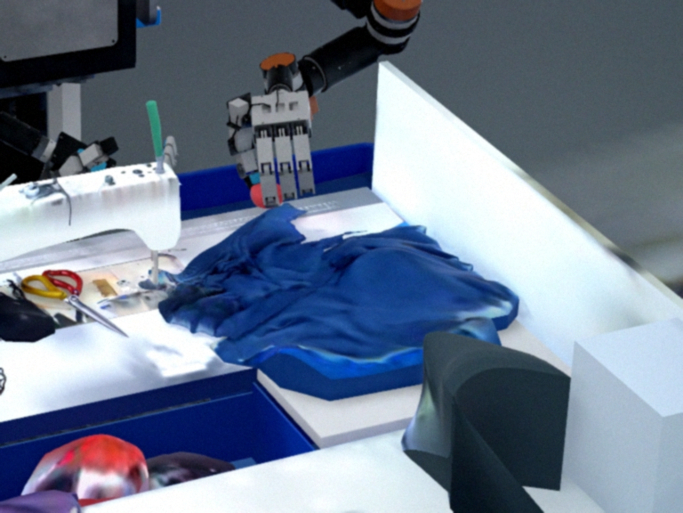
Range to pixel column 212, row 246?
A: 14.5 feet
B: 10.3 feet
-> A
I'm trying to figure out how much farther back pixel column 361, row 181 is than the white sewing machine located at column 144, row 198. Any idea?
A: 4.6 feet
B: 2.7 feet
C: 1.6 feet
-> A
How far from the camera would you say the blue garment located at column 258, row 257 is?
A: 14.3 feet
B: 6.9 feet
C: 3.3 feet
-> A
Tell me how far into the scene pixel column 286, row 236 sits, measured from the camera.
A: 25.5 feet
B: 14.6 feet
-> B
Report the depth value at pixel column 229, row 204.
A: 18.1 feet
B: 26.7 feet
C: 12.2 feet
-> A
